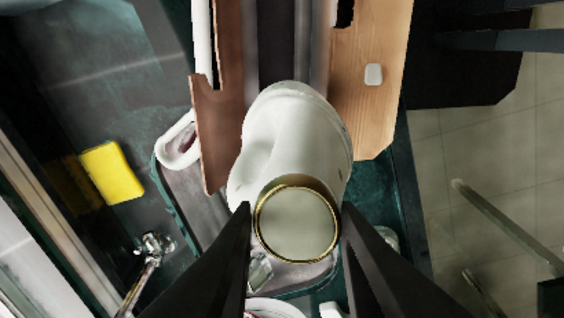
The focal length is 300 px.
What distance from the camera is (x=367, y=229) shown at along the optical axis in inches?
3.78

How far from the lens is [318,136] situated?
0.14 m

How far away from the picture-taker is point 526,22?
1.05m

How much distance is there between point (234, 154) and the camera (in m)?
0.30

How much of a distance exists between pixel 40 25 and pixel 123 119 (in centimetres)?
18.2

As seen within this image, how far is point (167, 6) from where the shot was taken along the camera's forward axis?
463mm

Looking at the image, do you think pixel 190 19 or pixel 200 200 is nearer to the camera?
pixel 190 19

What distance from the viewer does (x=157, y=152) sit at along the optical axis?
1.732ft

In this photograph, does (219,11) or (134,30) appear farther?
(134,30)

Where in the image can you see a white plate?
(282, 315)

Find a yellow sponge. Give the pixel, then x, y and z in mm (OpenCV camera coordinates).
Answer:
(117, 175), at (-302, 31, 548)

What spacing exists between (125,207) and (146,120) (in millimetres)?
193

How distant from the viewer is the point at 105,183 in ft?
1.82

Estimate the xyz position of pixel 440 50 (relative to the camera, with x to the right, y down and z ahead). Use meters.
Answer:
(0.587, -0.401, 1.087)

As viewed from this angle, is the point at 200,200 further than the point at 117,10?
Yes

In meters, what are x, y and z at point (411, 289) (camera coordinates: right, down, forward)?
(0.031, 0.031, 0.070)

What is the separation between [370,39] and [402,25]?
3.4cm

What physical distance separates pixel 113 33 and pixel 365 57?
16.17 inches

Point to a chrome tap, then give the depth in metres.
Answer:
(160, 247), 0.602 metres

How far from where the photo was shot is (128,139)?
546 millimetres
